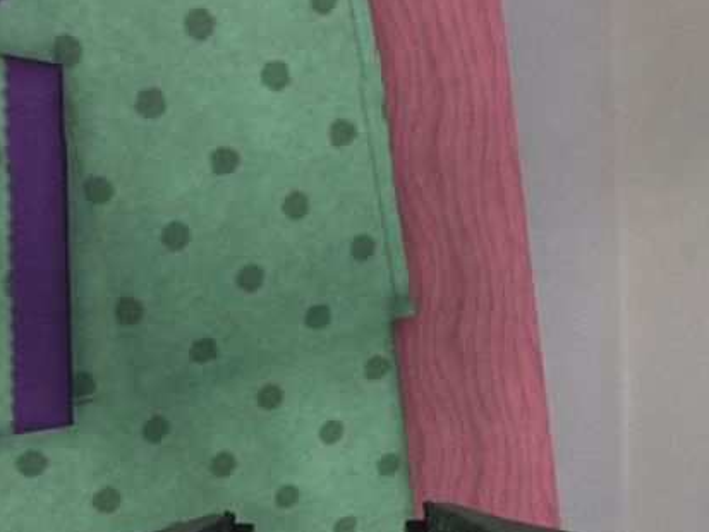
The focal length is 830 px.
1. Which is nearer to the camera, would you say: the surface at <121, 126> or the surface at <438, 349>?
The surface at <121, 126>, I think.
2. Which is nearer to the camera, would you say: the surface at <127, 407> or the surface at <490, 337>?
The surface at <127, 407>, I think.
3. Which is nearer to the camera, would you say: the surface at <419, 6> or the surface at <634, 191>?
The surface at <419, 6>, I think.
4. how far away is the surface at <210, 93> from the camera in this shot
About 227 mm.
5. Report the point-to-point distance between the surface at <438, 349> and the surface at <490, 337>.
Close to 20 mm.
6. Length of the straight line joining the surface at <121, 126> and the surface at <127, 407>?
About 84 mm, straight-line.
